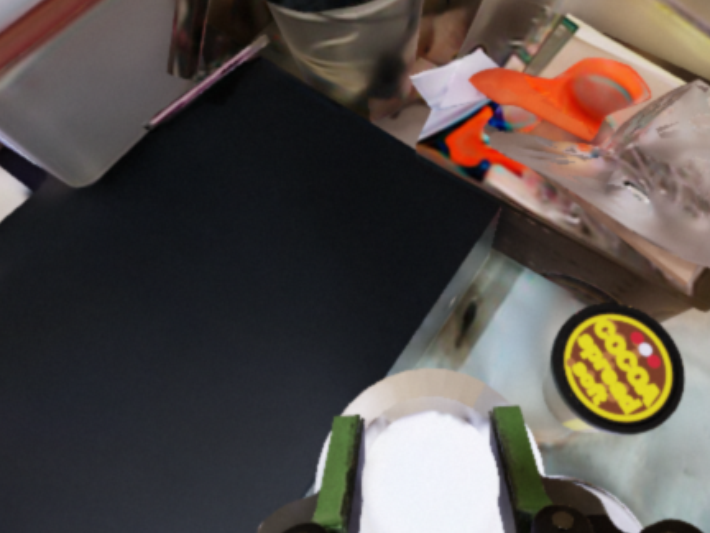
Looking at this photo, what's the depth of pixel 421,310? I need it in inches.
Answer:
About 16.4 inches.
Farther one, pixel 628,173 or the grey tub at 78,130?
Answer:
The grey tub at 78,130.
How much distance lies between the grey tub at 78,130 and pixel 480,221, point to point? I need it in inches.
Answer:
About 12.9 inches.
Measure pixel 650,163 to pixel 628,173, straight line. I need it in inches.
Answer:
About 0.9 inches.
